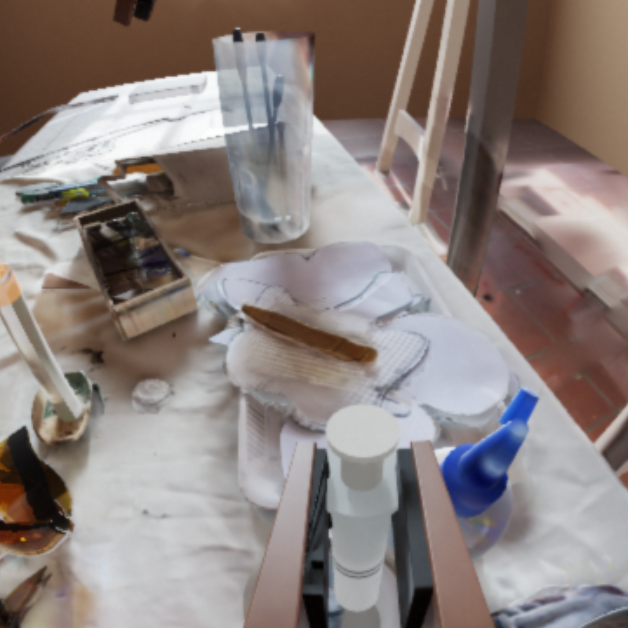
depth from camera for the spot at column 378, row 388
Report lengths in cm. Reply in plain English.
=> The camera is 32.9cm from the spot at column 378, row 388.
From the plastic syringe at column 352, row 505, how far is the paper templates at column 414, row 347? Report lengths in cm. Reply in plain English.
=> About 28.6cm, straight-line.
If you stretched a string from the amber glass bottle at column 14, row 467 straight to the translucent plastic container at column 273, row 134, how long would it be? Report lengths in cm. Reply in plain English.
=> The distance is about 38.3cm.
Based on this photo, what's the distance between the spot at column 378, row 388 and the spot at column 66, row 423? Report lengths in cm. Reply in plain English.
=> Close to 26.4cm.
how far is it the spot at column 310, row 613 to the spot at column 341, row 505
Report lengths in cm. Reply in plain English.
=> It's about 2.6cm.
